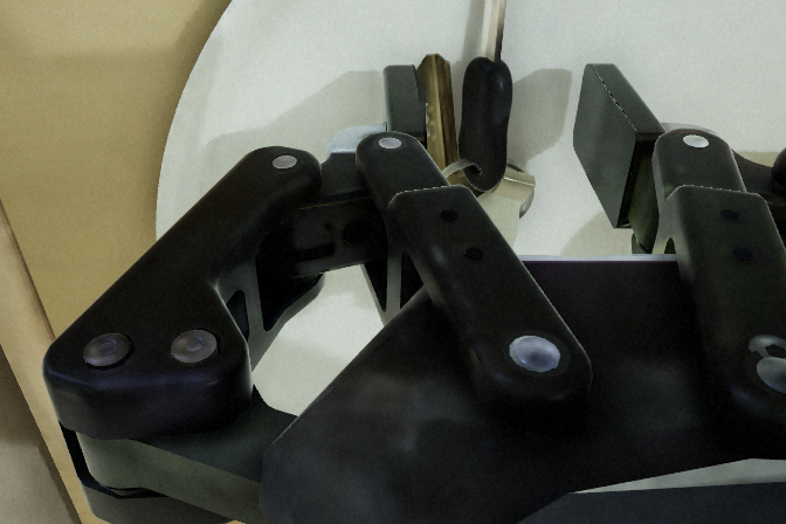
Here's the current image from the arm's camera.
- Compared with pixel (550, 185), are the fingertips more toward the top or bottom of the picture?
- top
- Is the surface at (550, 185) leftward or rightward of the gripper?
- right
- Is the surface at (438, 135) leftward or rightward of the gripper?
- left
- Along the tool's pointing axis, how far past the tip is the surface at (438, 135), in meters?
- 0.006 m
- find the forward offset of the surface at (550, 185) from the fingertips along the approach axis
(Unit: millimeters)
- 7 mm
